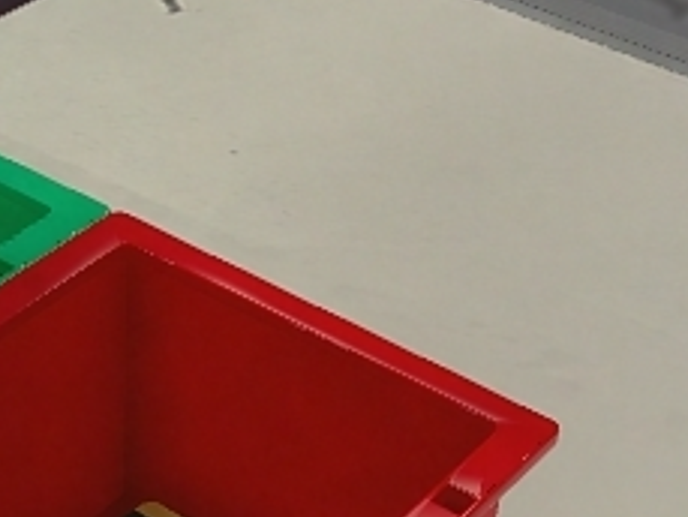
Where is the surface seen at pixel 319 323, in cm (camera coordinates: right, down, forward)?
(-0.5, 1.4, 49.6)

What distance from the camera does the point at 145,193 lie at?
0.676 meters

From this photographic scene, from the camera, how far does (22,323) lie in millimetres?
493

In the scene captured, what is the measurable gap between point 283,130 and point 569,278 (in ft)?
0.360

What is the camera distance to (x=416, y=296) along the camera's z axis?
643mm

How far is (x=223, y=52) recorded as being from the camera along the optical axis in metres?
0.747

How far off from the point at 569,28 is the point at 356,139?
133 mm

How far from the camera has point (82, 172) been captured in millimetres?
682

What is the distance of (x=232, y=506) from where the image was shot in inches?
21.11

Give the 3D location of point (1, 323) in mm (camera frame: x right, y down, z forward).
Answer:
(-73, 14, 487)

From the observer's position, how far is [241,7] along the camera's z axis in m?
0.772

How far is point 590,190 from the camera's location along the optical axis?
0.694 m

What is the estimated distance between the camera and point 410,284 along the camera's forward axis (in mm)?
647

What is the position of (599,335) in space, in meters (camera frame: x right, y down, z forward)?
(0.072, 0.021, 0.633)
